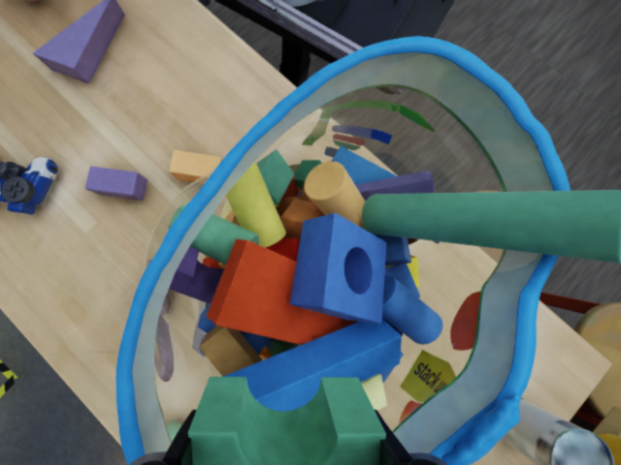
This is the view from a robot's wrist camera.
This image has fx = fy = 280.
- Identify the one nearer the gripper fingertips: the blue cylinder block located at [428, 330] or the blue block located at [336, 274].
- the blue block
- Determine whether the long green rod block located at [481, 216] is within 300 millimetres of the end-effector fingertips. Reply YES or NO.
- YES
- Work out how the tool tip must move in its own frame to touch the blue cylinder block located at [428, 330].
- right by 134 millimetres; up by 17 millimetres; forward by 117 millimetres
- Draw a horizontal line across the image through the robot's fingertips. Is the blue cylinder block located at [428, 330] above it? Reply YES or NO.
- YES
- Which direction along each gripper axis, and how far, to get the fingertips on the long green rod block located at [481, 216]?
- right by 133 millimetres; up by 107 millimetres; forward by 40 millimetres
